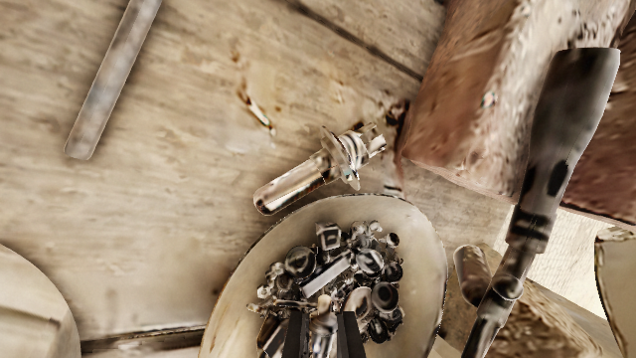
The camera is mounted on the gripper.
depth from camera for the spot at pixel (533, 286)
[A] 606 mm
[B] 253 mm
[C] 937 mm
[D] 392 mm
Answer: B
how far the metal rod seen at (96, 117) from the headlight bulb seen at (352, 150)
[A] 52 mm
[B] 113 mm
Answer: B
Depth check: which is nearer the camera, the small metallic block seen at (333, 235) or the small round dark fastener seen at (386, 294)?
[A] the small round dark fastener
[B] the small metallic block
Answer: B
